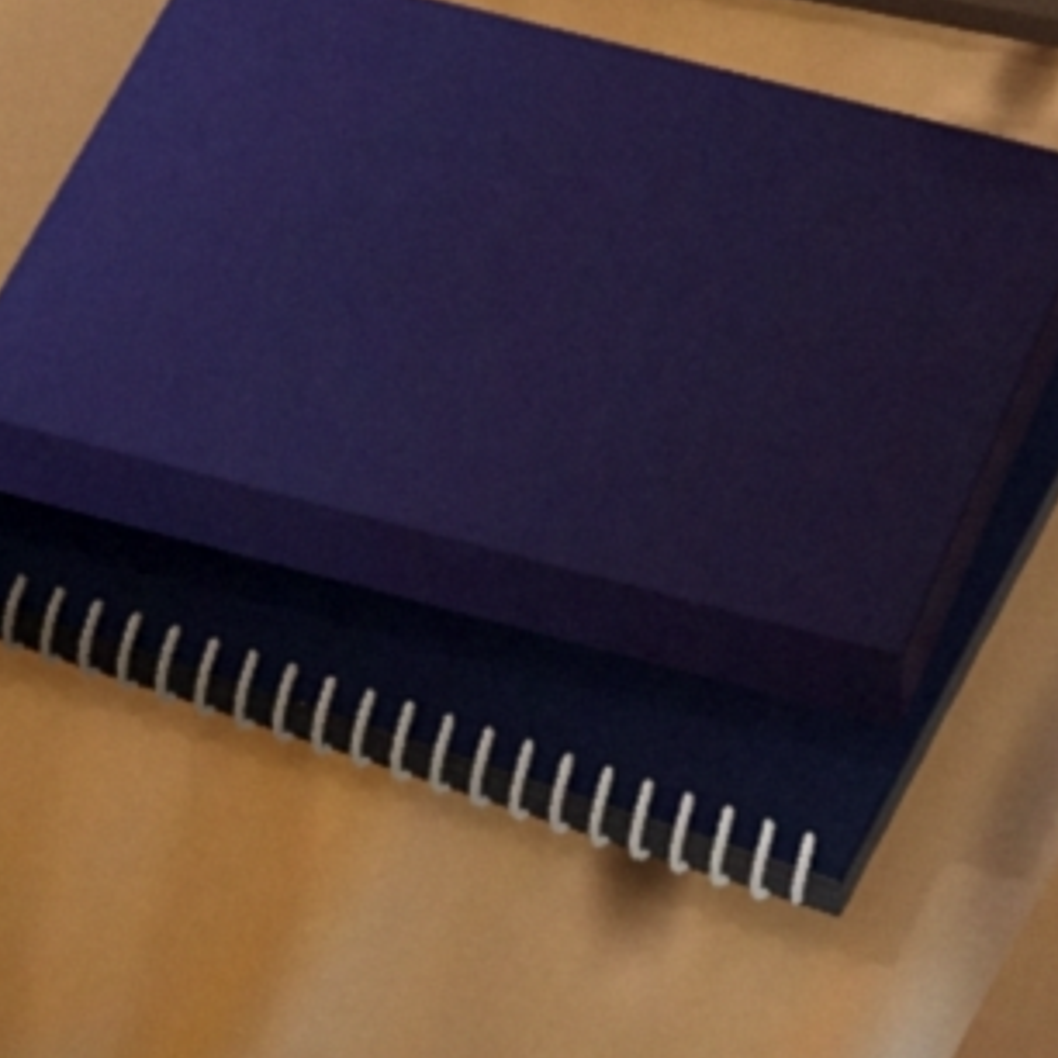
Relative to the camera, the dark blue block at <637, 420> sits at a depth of 4.4 feet.
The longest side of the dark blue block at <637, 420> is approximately 0.7 feet.
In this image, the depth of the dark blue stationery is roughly 4.4 feet.
